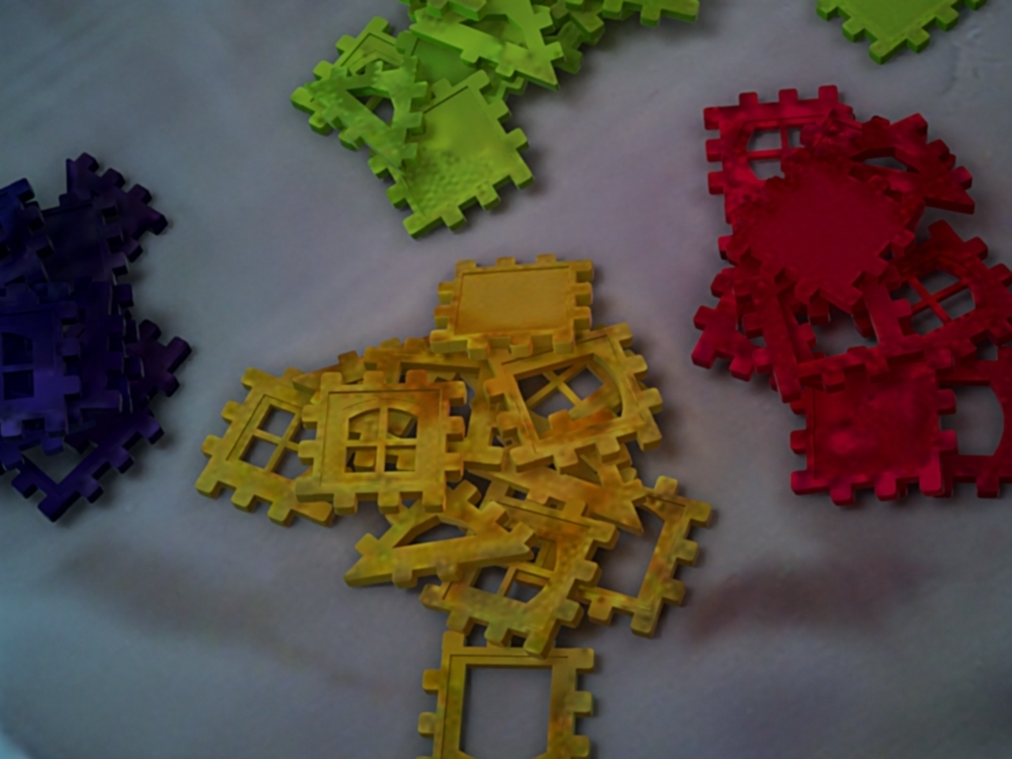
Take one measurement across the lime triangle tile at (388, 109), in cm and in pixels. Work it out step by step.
True span ≈ 3.6 cm
Edges: (344, 134), (430, 87)
Span in the image = √((430 - 344)² + (134 - 87)²) = 98 px
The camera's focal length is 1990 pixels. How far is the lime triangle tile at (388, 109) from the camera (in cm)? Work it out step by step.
Distance = focal length × true span / span in the image = 1990 × 3.6 / 98 = 73.1 cm
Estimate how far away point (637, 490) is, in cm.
64.6
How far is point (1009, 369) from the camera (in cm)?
65.6
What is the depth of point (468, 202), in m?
0.718
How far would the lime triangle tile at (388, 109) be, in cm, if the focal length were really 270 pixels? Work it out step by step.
Distance = focal length × true span / span in the image = 270 × 3.6 / 98 = 9.9 cm
